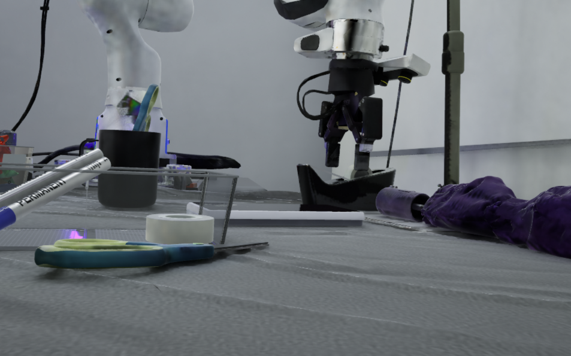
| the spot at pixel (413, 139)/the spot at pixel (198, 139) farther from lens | The spot at pixel (198, 139) |
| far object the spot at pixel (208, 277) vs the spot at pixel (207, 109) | The spot at pixel (207, 109) |
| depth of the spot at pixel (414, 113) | 1.63 metres |
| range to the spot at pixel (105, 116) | 1.20 metres |
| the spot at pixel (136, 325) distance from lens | 0.25 metres |
